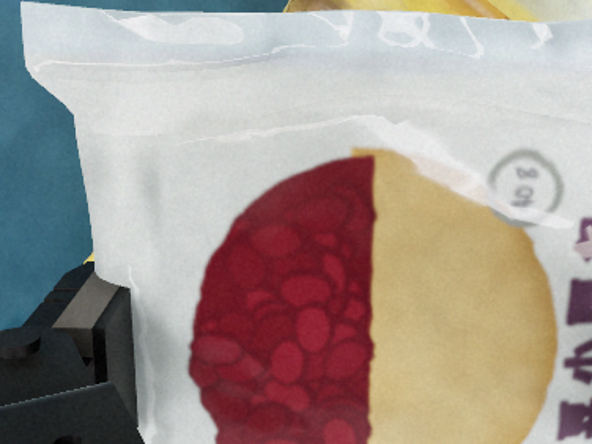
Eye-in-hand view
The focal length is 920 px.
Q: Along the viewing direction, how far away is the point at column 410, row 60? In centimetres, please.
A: 12.8 cm
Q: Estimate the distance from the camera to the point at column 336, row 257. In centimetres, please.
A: 12.4 cm
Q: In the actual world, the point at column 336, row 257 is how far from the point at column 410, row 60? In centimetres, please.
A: 3.0 cm
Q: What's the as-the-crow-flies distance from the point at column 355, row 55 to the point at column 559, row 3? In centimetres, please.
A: 7.5 cm
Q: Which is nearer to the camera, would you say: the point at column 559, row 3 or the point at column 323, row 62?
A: the point at column 323, row 62
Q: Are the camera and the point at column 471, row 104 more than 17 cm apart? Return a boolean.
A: false
